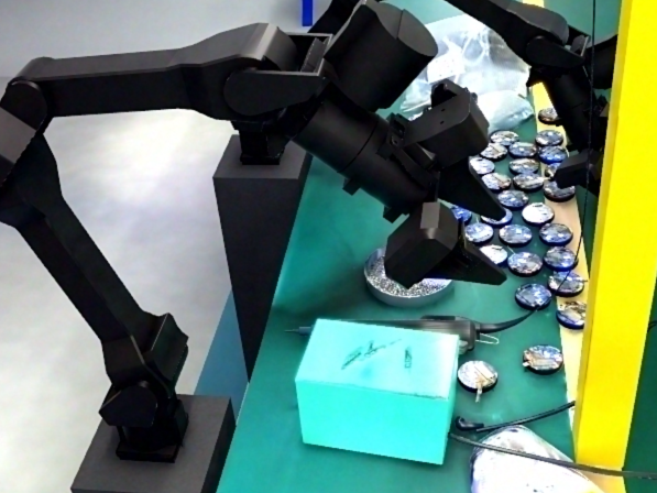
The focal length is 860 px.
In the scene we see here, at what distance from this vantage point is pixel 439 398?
0.833m

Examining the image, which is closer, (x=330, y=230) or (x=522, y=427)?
(x=522, y=427)

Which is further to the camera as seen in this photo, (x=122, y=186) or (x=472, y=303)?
(x=122, y=186)

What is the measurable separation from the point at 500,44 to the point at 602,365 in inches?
34.87

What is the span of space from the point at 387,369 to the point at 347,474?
121 millimetres

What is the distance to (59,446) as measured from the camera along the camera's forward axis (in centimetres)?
191.8

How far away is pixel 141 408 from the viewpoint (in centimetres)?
86.0

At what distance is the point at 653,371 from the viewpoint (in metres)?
0.986

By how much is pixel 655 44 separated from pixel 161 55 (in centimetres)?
36.9

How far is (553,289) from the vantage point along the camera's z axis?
1.089 metres

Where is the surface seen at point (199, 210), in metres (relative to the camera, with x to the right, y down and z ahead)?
(-0.393, -0.109, 2.640)

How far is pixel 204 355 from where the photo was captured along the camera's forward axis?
2.119 m

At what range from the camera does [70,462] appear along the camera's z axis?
187.8cm

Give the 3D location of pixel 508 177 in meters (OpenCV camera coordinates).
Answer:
(0.274, -0.104, 1.306)

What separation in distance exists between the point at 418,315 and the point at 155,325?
36.1 cm

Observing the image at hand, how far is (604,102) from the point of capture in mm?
1174

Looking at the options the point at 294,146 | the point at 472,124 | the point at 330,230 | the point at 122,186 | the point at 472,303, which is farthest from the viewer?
the point at 122,186
